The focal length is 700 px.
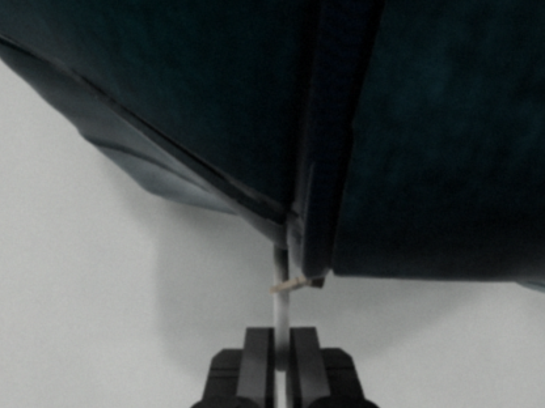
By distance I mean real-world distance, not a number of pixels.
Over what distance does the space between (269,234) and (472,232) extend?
0.101 ft

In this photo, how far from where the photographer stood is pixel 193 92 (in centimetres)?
6.6

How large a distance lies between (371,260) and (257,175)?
16mm

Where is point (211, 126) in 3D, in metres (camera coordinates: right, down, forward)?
(-0.006, -0.008, 0.068)

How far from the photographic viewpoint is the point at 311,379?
12.6 cm

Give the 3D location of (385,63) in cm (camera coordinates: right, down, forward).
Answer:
(0.9, -1.1, 5.5)

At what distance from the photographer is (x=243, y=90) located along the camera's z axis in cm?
6.2

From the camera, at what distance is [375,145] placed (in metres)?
0.061

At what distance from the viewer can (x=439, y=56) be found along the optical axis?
2.11 inches

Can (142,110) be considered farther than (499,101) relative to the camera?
Yes

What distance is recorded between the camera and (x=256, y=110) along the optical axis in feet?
0.208

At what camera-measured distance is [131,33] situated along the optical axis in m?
0.064

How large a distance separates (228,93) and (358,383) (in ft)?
0.280

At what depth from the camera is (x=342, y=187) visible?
0.221ft

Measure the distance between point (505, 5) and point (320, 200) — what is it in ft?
0.082

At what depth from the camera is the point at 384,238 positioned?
0.233ft

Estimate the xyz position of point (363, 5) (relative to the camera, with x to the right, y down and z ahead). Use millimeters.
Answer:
(7, -15, 53)
